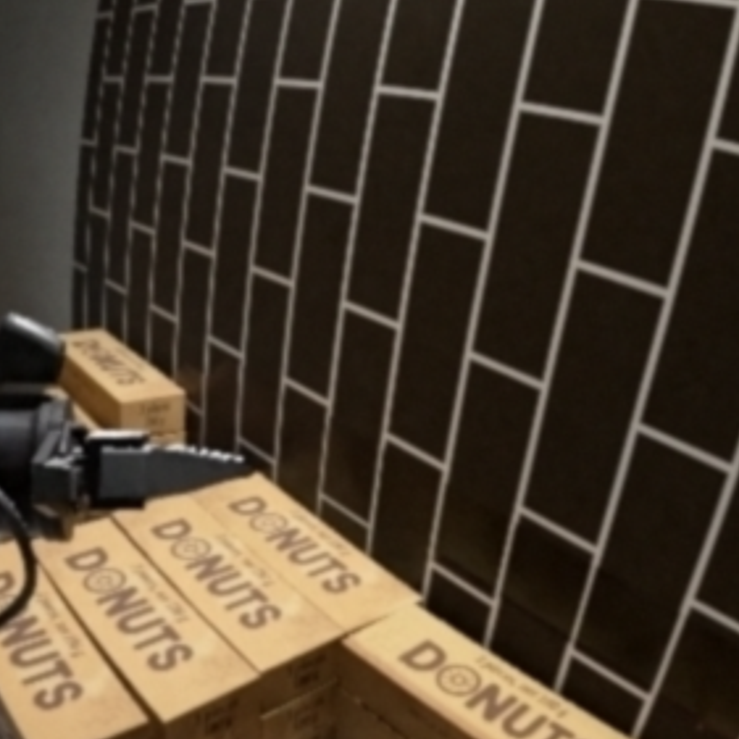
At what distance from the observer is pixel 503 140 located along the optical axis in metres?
0.58

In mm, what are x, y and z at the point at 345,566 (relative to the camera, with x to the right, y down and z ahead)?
(-26, 191, 742)

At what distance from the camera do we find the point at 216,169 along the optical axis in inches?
35.08

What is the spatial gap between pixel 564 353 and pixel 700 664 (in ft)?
0.83

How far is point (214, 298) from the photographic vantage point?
36.42 inches

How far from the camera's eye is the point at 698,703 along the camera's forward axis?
1.649ft

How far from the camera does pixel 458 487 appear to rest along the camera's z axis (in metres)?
0.66

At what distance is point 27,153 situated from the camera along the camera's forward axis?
142.9 centimetres

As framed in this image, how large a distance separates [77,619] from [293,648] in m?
0.20

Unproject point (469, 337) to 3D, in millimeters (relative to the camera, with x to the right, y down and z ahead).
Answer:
(81, -26, 631)

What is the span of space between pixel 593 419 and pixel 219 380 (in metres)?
0.52

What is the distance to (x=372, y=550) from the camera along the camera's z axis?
76.4 centimetres

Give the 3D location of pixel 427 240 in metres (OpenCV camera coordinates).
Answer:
(0.047, -0.109, 0.653)

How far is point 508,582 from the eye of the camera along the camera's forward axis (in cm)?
63.1

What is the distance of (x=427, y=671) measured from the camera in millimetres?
608
